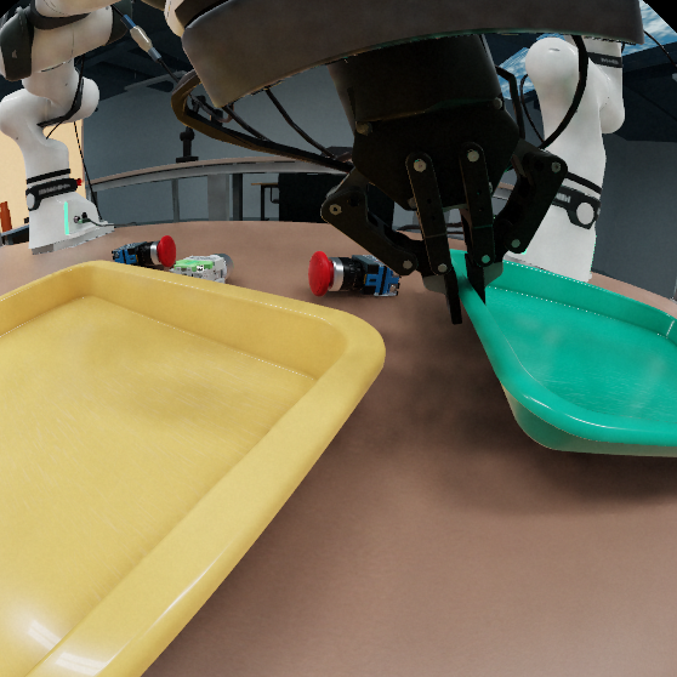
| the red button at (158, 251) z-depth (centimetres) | 33.6 |
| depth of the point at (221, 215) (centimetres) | 112.8 |
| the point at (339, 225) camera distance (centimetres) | 15.6 |
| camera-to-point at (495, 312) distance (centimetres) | 22.5 |
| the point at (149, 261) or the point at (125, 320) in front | point at (125, 320) |
